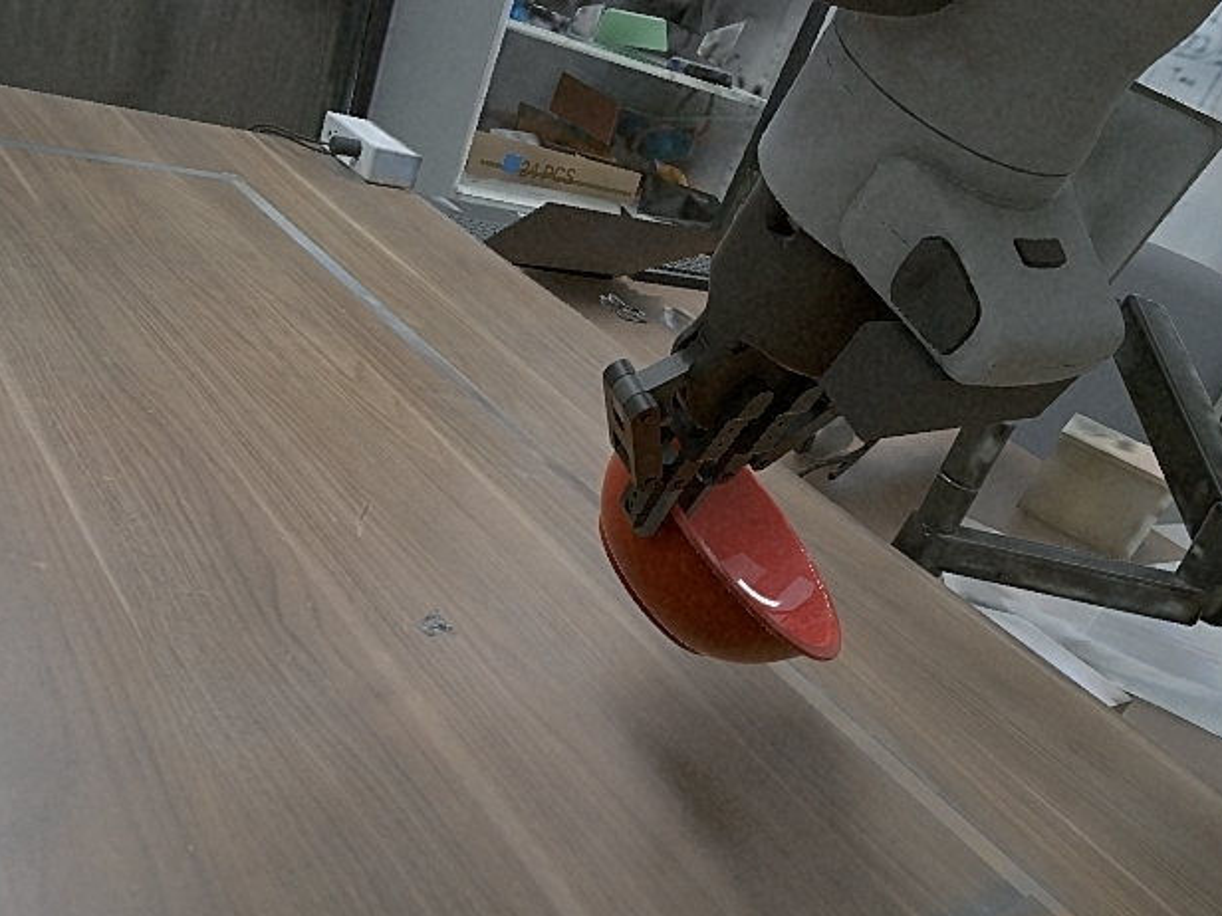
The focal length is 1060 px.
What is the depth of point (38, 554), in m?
0.529
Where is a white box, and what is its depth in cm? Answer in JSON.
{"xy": [383, 163], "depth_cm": 132.9}
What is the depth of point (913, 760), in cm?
62.9
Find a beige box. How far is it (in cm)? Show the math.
Position in the image: (1123, 514)
Endpoints: (1076, 537), (1114, 462)
Apparent span = √((1114 - 1076)² + (537 - 462)²) = 84 px
Physical span ≈ 9.5 cm
Distance = focal length × physical span / apparent span = 1060 × 9.5 / 84 = 119.9 cm
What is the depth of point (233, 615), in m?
0.538
